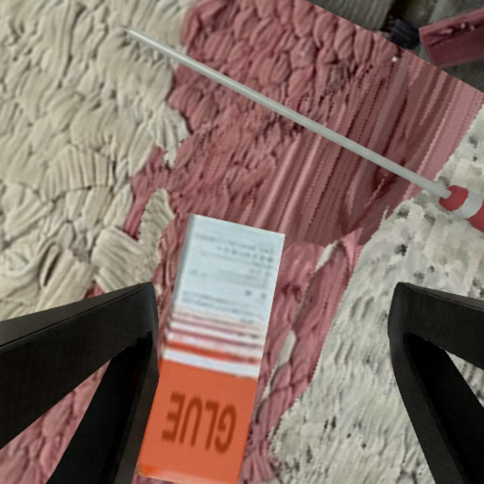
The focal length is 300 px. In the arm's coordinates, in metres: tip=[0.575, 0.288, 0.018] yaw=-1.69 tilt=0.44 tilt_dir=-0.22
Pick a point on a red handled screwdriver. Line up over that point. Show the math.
Red handled screwdriver: pixel (462, 197)
Going straight down, the gripper lands at: (255, 289)
Gap right in the image ~ 0.089 m
Gap up in the image ~ 0.038 m
Image right, in the arm's axes = (cos(yaw), sin(yaw)) = (cos(-1.69), sin(-1.69)) = (-0.119, -0.993)
Image up, in the arm's axes = (-sin(yaw), cos(yaw)) = (0.993, -0.119)
Move = gap right * image right + gap up * image up = 0.089 * (-0.119, -0.993) + 0.038 * (0.993, -0.119) = (0.027, -0.093) m
Target = tip + move = (0.575, 0.288) + (0.027, -0.093) = (0.602, 0.195) m
Distance to move = sqrt(0.027**2 + (-0.093)**2) = 0.097 m
Lined up to begin with (within 0.02 m)? 0.097 >= 0.02, so no
